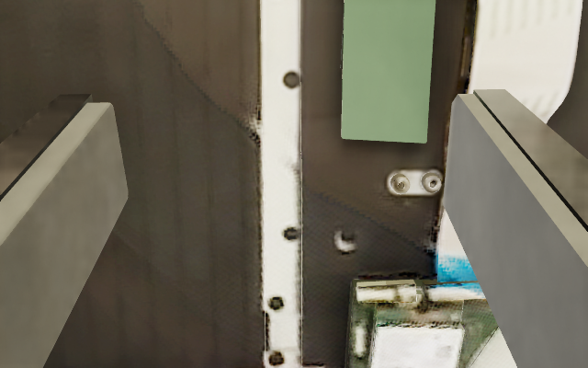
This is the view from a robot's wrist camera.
* **the green rectangular plate near column 399, row 60 z distance from camera:** 126 mm.
* **point-to-point distance pixel column 395, row 146–the green rectangular plate near column 399, row 60:** 20 mm.
* **pixel column 175, row 160 → pixel column 259, row 279 length:** 36 mm.
* **pixel column 327, row 149 z distance from camera:** 134 mm.
* **depth to pixel column 39, row 213:** 51 mm.
* **pixel column 111, row 112 z distance from camera:** 72 mm.
* **pixel column 259, row 279 distance to camera:** 142 mm.
